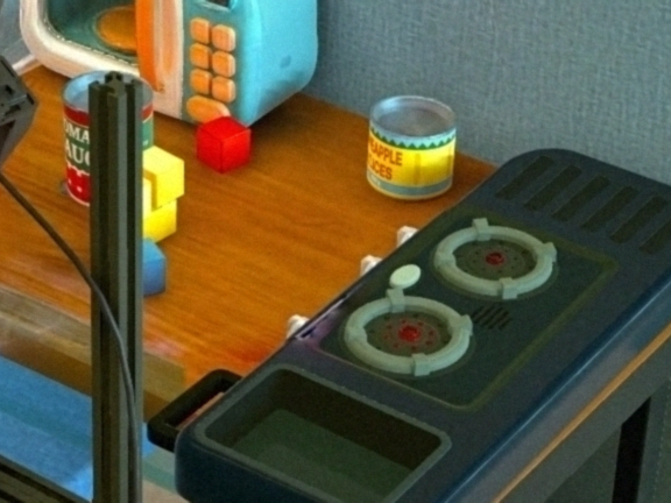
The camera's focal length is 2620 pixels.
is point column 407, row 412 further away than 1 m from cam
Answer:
Yes.
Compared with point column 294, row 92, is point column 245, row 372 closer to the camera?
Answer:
Yes.
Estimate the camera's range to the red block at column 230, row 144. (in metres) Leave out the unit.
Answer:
2.0
